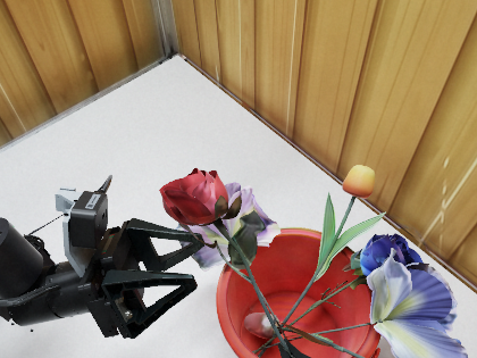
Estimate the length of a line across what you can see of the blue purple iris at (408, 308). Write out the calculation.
Real span ~ 10.8 cm
Edge pixels: (390, 349), (429, 265)
Span in the image = sqrt((429 - 390)**2 + (349 - 265)**2) = 93 px
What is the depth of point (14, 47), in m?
0.923
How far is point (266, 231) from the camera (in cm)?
55.4
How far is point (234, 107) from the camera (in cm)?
98.4
